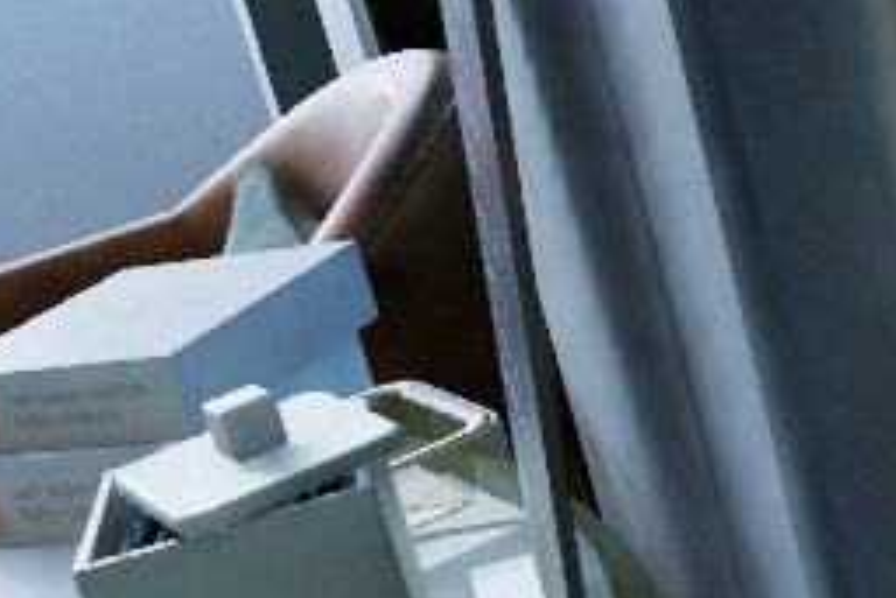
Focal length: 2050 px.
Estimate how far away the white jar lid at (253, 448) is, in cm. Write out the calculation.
True size ≈ 5.7 cm
Opposite edges: (133, 501), (353, 405)
Size in the image = √((353 − 133)² + (501 − 405)²) = 240 px
Depth = focal length × true size ÷ size in the image = 2050 × 5.7 ÷ 240 = 48.7 cm
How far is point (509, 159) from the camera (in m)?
0.420
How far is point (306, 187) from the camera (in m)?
1.393
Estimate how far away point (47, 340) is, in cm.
75.4
